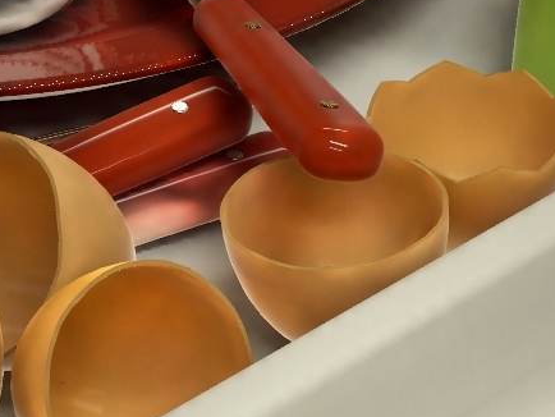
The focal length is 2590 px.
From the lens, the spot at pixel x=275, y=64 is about 52.3 centimeters away.
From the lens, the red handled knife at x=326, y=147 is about 48.9 centimeters away.
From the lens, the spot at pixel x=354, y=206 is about 52.6 centimeters away.
